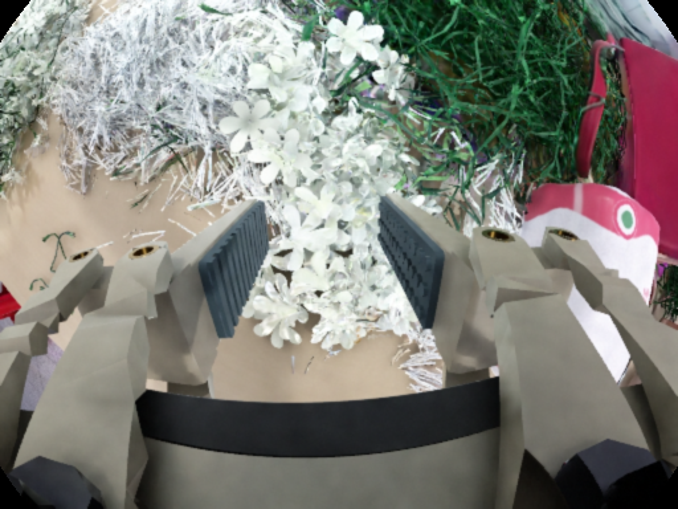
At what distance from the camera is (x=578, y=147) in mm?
117

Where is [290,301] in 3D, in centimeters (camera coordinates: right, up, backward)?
(-2.9, -2.8, -16.0)

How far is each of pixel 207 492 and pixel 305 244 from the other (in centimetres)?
13.1

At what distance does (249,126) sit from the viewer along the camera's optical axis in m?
0.139

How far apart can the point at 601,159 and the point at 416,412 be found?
0.225 meters

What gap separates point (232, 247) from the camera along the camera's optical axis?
6.1 centimetres

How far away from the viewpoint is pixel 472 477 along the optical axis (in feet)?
0.041

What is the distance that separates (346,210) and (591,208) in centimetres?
13.4

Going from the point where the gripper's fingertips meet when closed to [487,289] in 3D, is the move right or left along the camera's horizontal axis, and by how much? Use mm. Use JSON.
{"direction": "right", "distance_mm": 25}

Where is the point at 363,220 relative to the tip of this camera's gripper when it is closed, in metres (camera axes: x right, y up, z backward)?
(0.019, 0.004, -0.033)

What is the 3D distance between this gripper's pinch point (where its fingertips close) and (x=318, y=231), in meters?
0.036

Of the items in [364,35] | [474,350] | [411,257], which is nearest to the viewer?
[474,350]

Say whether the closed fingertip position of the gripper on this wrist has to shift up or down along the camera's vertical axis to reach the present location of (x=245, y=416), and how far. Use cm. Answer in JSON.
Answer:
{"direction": "down", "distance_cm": 2.5}

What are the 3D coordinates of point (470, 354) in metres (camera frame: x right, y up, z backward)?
(0.025, -0.019, -0.045)

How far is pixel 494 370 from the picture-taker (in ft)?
0.536

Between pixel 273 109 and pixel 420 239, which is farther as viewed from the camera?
pixel 273 109

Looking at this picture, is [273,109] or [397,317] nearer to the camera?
[273,109]

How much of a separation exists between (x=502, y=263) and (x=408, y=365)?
0.168 metres

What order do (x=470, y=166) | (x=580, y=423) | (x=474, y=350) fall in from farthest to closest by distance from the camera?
(x=470, y=166) > (x=474, y=350) > (x=580, y=423)

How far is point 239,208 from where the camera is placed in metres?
0.084

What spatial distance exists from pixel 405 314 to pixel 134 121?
0.225 m

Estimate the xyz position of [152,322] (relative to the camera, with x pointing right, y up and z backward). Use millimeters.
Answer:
(-32, -12, -38)

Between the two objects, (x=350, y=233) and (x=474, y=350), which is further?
(x=350, y=233)

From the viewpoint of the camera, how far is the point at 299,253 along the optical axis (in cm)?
14.5

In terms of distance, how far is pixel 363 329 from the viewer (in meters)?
0.167

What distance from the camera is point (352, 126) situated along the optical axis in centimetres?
12.7
